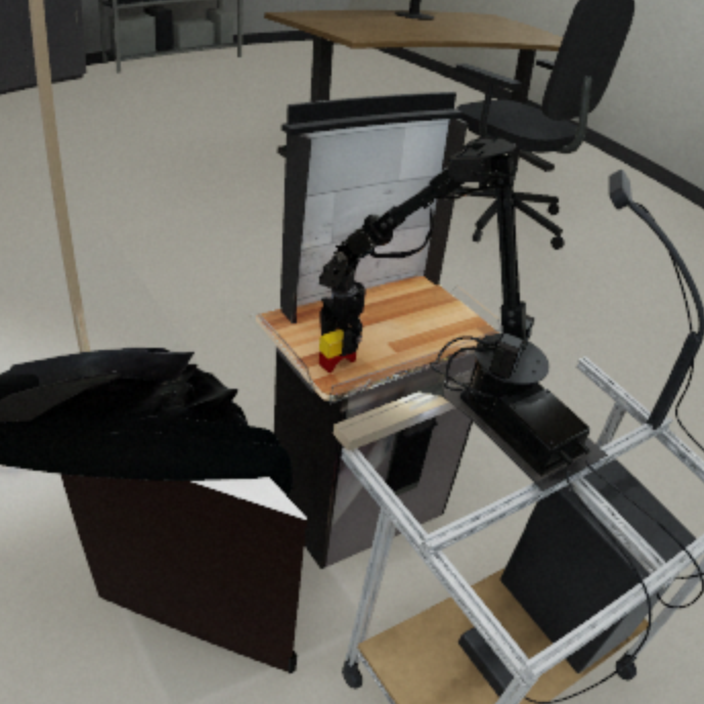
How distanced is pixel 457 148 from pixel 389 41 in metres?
1.58

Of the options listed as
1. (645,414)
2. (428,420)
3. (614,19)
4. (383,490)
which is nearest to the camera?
(383,490)

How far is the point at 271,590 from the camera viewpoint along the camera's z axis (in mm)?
1071

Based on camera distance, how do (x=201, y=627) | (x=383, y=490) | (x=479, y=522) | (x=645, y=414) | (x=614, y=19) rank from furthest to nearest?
1. (x=614, y=19)
2. (x=201, y=627)
3. (x=645, y=414)
4. (x=383, y=490)
5. (x=479, y=522)

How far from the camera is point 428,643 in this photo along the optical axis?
1.14 metres

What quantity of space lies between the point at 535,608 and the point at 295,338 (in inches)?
26.36

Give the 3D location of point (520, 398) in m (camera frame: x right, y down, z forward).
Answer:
(0.246, 0.064, 0.972)

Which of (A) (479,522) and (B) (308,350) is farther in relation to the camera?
(B) (308,350)

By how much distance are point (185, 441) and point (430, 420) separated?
1.225 ft

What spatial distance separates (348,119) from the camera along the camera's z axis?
1094 mm

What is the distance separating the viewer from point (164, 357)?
1105mm

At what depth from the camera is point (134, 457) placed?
0.95 m

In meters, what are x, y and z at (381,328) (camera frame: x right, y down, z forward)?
(0.055, -0.044, 1.256)

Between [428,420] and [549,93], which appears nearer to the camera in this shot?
[428,420]

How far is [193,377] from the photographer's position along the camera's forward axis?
3.639ft

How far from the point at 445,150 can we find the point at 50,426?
2.820 feet

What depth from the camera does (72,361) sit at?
1102 mm

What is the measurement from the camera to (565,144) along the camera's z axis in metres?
2.61

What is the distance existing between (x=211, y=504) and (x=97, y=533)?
1.053 ft

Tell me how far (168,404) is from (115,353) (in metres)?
0.16

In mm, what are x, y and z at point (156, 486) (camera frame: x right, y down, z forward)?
(-300, 204, 1000)

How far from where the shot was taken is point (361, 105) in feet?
3.61

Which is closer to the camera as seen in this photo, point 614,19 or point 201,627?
point 201,627
